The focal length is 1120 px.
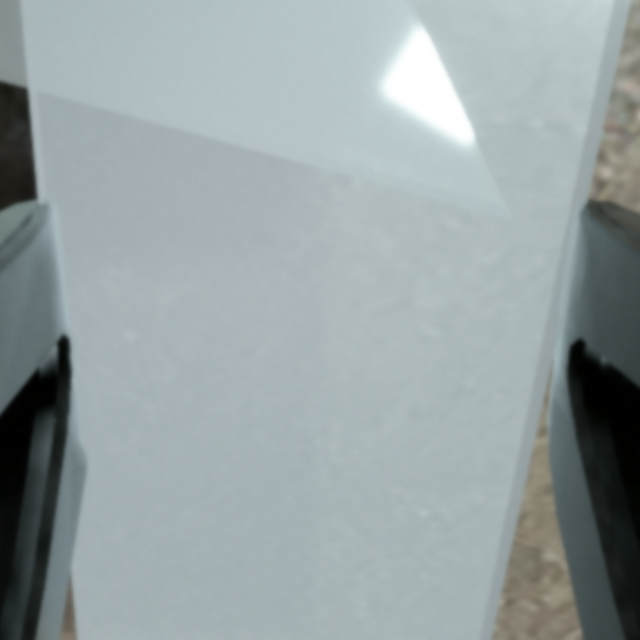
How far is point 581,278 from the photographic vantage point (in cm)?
8.6

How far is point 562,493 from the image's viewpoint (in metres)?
0.089

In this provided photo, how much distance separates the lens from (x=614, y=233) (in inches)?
3.16

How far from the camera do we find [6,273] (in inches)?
2.61

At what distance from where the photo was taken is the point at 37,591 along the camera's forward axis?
3.02 inches

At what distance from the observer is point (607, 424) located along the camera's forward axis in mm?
86

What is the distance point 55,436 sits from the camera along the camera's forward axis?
0.083m

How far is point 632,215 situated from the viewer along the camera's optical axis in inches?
3.46

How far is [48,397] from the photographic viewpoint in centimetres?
9.0

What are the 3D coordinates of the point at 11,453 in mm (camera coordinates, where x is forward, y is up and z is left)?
(82, -10, 23)
